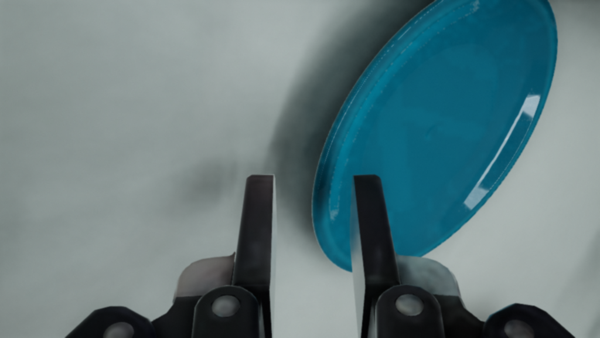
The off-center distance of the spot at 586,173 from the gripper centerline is 12.5 centimetres right.
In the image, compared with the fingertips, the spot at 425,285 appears lower.
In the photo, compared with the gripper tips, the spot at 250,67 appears higher.
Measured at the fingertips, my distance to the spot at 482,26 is 7.1 centimetres.
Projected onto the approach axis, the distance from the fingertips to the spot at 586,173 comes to 10.1 centimetres.
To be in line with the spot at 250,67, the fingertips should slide 1.5 centimetres left.
